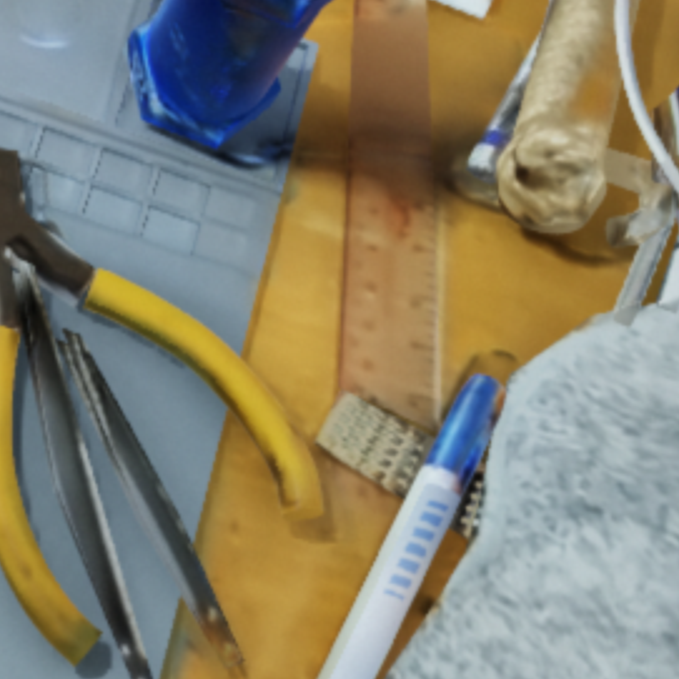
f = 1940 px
Between the steel tweezers at column 121, row 617 and the twine roll at column 570, row 93, the object deeper in the scene is the twine roll.
The twine roll at column 570, row 93 lies at a distance from the steel tweezers at column 121, row 617 of about 18cm.
From the lens, point column 43, row 487 is about 45cm away.
The depth of the ruler at column 397, row 266 is 50cm.
